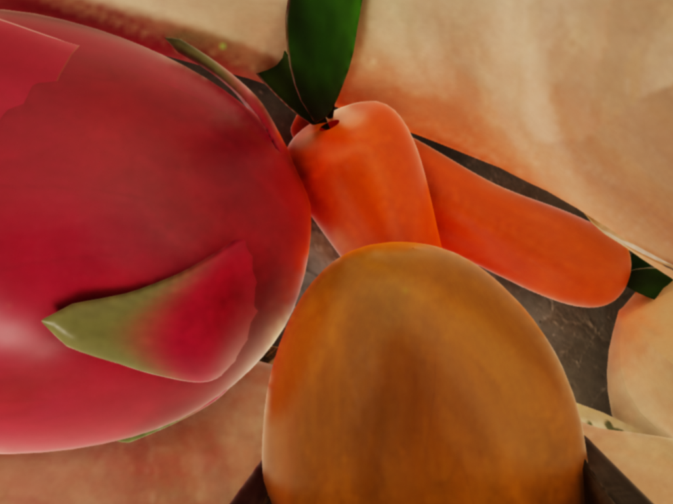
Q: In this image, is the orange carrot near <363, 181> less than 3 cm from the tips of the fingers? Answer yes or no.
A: No.
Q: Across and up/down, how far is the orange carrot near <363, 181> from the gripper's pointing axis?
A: 1.2 cm to the left, 4.2 cm up.
